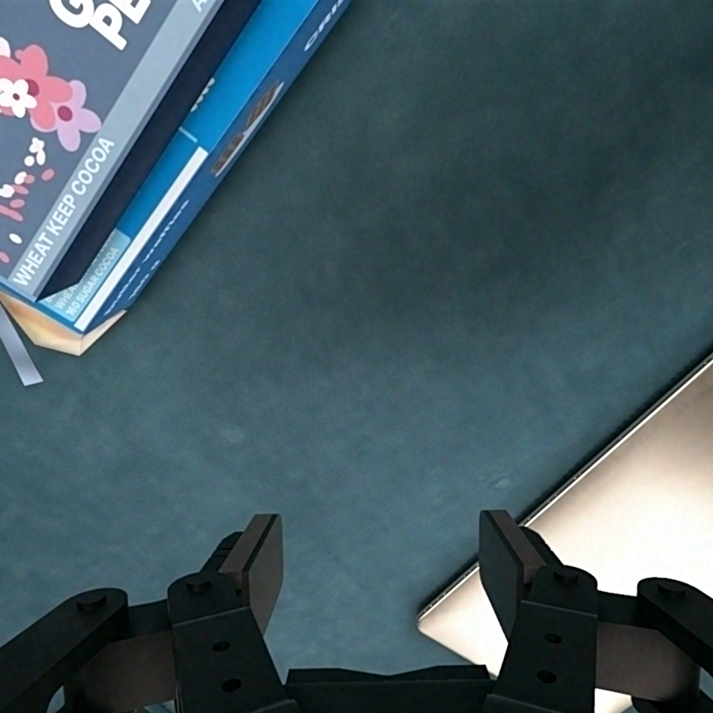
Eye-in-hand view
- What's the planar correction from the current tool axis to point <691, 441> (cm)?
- 19.6 centimeters right and 1.1 centimeters down.
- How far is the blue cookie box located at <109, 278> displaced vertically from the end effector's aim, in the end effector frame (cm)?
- 8.1 centimeters up.
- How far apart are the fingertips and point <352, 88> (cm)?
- 21.2 centimeters.
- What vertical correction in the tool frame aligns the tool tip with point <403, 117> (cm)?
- 16.3 centimeters up.
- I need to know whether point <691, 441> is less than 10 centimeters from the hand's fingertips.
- No.
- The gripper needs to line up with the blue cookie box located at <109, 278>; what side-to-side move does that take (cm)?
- 11.1 centimeters left.
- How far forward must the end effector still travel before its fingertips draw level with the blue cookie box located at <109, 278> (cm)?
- 7.8 centimeters.
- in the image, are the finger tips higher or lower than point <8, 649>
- Higher.
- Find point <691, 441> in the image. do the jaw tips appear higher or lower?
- Lower.
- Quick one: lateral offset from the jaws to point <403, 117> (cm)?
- 1.3 centimeters right.
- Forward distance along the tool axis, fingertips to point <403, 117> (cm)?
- 12.5 centimeters.
